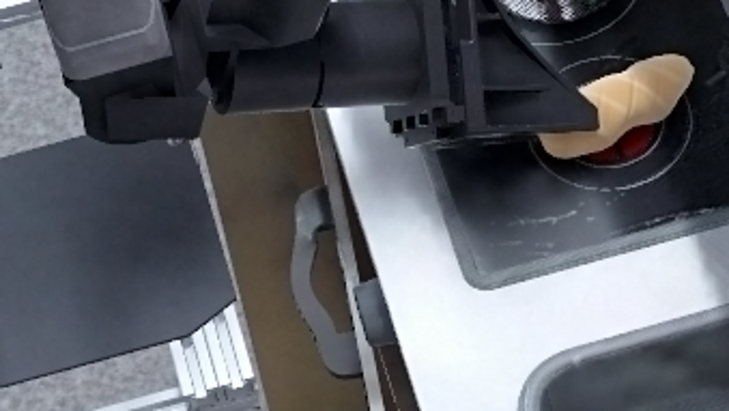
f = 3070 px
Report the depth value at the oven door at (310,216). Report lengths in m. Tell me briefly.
1.88 metres, roughly.
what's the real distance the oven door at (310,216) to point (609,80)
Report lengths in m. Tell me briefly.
Roughly 0.27 metres.
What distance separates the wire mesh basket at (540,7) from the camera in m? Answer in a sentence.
I'd say 1.73 metres.
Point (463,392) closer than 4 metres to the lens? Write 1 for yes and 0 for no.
1
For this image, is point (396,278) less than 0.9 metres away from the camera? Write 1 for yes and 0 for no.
0
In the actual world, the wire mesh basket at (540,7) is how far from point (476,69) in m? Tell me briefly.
Around 0.13 metres, point to point.
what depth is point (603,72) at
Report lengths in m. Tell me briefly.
Roughly 1.72 metres from the viewpoint.
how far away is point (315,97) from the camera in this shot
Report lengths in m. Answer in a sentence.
Point (315,97) sits about 1.61 metres away.
